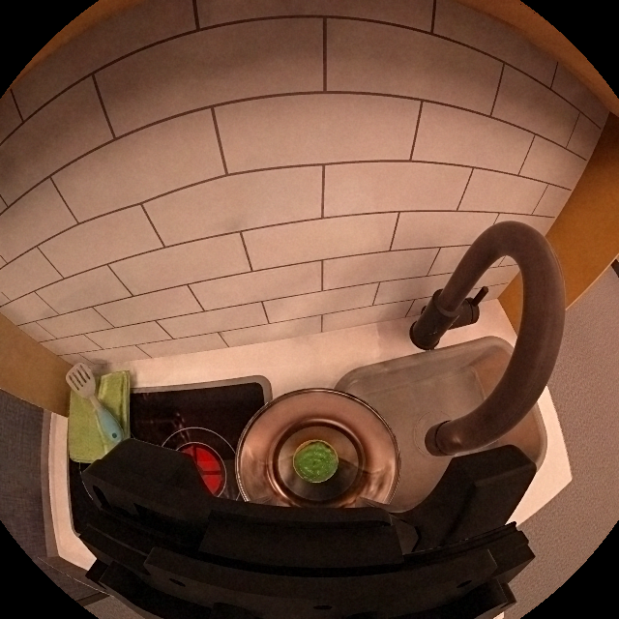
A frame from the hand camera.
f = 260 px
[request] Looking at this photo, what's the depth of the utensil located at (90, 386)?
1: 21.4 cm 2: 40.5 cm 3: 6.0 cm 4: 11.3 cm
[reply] 1
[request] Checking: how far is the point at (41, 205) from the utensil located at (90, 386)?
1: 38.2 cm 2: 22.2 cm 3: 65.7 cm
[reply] 2
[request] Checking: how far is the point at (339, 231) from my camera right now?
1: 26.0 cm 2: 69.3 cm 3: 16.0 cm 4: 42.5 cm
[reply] 3
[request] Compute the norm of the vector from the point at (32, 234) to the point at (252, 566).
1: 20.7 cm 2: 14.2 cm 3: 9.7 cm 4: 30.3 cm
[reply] 1
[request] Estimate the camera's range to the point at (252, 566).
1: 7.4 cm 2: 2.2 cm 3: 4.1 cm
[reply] 2
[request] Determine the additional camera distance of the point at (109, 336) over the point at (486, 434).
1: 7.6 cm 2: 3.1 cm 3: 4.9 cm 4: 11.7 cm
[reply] 4
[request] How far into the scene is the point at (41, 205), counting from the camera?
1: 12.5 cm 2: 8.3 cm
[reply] 2
